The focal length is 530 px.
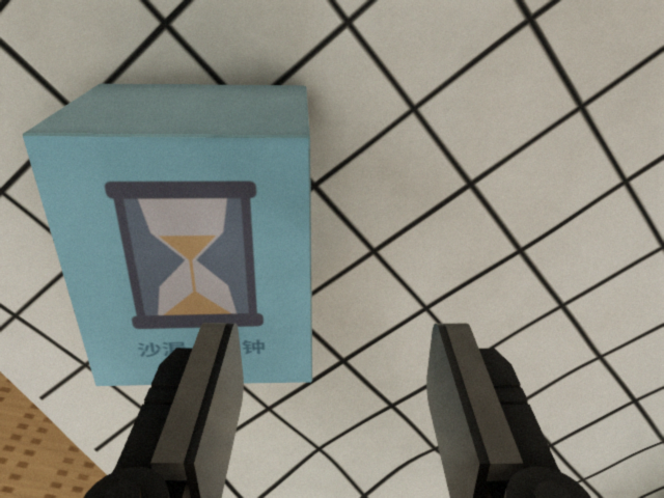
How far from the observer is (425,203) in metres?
0.21

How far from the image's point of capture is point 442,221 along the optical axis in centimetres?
21.4

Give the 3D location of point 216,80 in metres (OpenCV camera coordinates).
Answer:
(-0.040, -0.059, 0.186)

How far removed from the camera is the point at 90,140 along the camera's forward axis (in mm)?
134

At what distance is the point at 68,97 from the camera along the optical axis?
18.8 cm

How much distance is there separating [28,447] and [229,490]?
1.614ft

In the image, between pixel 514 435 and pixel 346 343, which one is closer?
pixel 514 435

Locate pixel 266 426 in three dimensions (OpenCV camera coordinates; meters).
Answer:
(-0.033, 0.090, 0.269)

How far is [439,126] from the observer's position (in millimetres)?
195

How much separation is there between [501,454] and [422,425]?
198 mm

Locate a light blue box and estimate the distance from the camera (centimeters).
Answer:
(229,226), 14.6 centimeters

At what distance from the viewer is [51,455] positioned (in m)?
0.64

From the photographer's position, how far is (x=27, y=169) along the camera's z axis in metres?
0.20

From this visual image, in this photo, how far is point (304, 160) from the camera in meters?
0.14

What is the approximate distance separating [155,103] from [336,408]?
170 millimetres

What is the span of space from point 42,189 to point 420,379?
0.600 ft

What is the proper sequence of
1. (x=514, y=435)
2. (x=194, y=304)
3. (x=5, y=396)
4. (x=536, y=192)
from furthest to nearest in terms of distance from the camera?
1. (x=5, y=396)
2. (x=536, y=192)
3. (x=194, y=304)
4. (x=514, y=435)
